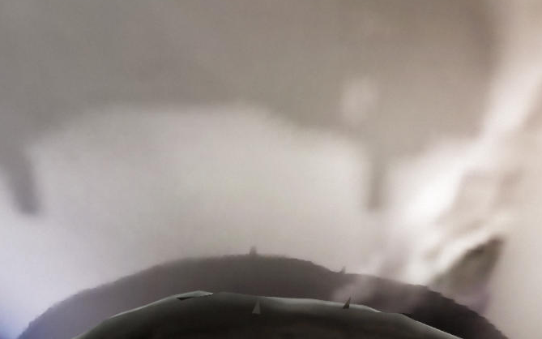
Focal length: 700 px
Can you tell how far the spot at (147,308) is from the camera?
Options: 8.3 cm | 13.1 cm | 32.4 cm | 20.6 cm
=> 20.6 cm
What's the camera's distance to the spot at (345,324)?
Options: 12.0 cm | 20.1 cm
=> 20.1 cm
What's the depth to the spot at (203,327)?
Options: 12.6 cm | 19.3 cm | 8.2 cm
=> 19.3 cm
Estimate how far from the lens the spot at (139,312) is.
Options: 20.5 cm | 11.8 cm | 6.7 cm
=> 20.5 cm
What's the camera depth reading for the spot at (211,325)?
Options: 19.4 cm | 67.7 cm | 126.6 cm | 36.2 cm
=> 19.4 cm
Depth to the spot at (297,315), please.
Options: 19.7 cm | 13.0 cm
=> 19.7 cm
